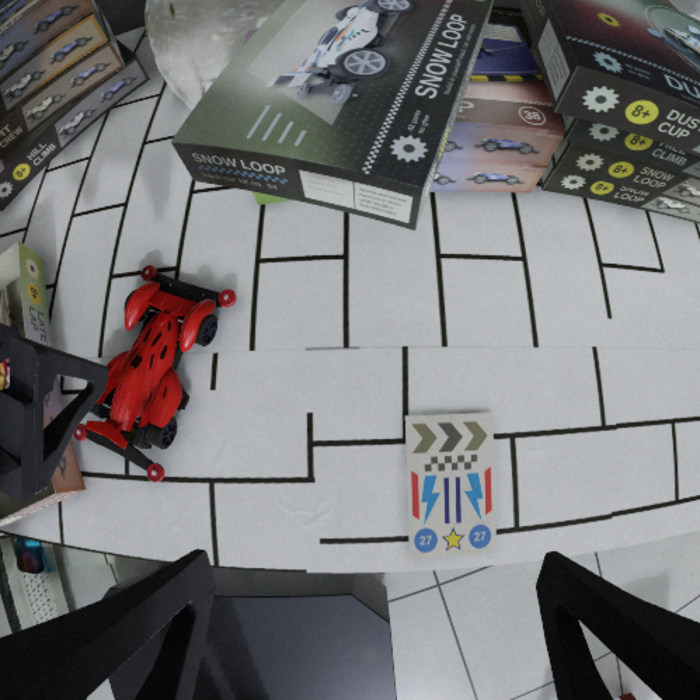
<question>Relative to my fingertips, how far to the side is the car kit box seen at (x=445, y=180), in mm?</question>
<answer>My estimate is 53 mm right.</answer>
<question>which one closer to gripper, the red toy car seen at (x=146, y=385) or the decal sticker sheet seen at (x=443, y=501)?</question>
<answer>It's the decal sticker sheet that's closer.</answer>
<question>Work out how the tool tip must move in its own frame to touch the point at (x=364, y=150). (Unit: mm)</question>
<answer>6 mm left, 125 mm up and 127 mm forward to reach the point at (x=364, y=150).</answer>
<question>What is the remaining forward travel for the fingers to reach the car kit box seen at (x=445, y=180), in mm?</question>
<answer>Something like 255 mm.</answer>
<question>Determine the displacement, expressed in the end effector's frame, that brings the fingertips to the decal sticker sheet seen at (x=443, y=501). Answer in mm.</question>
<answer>The fingertips will meet the decal sticker sheet seen at (x=443, y=501) after a gripper-frame move of 46 mm right, 86 mm down and 155 mm forward.</answer>
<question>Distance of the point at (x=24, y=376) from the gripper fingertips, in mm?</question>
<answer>Approximately 153 mm.</answer>
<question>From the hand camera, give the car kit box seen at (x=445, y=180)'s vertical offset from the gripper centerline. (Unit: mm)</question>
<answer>It's 130 mm up.</answer>
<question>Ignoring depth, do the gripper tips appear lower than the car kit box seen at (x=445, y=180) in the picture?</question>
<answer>Yes.</answer>
